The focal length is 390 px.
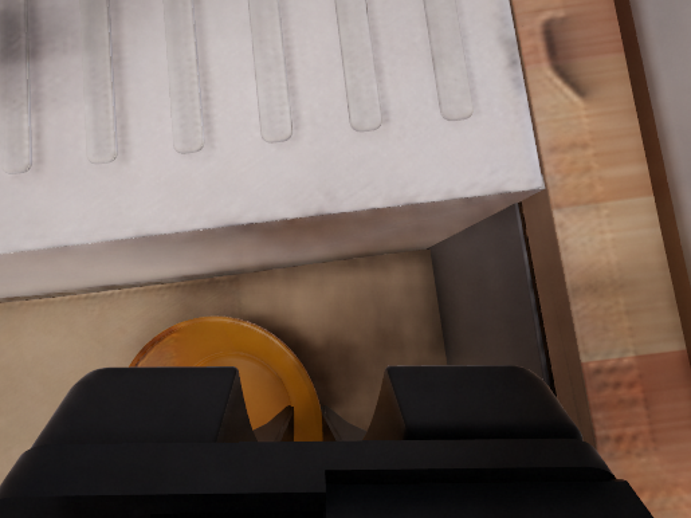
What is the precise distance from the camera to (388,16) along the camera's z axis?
8.2 centimetres

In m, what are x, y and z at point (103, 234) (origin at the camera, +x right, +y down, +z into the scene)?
(-0.049, -0.005, 0.076)

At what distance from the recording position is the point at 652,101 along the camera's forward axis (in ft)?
0.257

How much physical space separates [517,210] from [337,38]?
2.17 inches

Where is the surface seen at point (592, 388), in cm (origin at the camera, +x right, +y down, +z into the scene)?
(4.5, 2.4, 7.7)

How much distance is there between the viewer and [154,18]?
8.1 cm

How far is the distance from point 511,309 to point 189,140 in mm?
85

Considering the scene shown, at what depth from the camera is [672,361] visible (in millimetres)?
78

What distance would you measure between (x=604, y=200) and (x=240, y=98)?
0.247ft

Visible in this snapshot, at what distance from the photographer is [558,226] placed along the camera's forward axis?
7.9 centimetres

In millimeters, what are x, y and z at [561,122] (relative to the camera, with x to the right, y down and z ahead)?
(43, -27, 82)

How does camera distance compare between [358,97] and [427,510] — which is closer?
[427,510]

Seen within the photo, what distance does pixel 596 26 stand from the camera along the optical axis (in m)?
0.084

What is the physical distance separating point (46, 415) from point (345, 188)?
175 mm

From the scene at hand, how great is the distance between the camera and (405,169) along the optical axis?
0.260ft

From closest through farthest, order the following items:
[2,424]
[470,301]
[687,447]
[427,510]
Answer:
[427,510]
[687,447]
[470,301]
[2,424]

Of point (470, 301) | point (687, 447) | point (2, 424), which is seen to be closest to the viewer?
point (687, 447)

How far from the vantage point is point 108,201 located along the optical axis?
0.076m

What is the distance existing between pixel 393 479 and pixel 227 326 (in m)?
0.116

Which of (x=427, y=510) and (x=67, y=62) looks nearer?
(x=427, y=510)

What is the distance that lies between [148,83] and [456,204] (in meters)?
0.071

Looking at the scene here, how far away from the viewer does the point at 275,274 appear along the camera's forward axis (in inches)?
6.69

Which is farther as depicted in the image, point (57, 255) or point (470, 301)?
point (470, 301)
